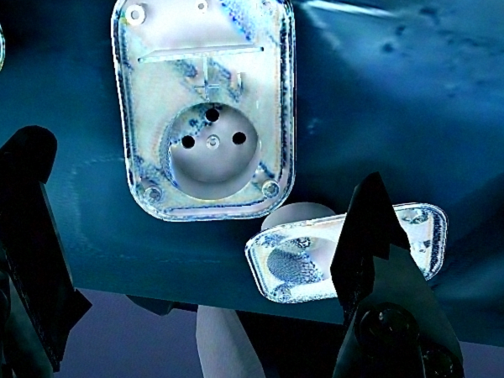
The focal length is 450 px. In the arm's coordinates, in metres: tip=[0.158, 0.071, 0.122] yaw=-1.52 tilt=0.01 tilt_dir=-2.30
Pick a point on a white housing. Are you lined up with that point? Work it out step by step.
White housing: pixel (185, 60)
Spot straight below the gripper: (208, 102)
Offset right in the image ~ -0.008 m
Offset up in the image ~ 0.021 m
Image right, in the arm's axes = (cos(yaw), sin(yaw)) = (cos(-1.52), sin(-1.52)) = (0.051, -0.999)
Image up, in the arm's axes = (-sin(yaw), cos(yaw)) = (0.999, 0.051)
Move = offset right * image right + offset up * image up = -0.008 * (0.051, -0.999) + 0.021 * (0.999, 0.051) = (0.021, 0.009) m
New position = tip + move = (0.158, 0.071) + (0.021, 0.009) = (0.179, 0.080) m
Distance to move = sqrt(0.021**2 + 0.009**2) = 0.023 m
Lined up (within 0.02 m)? 0.023 >= 0.02, so no
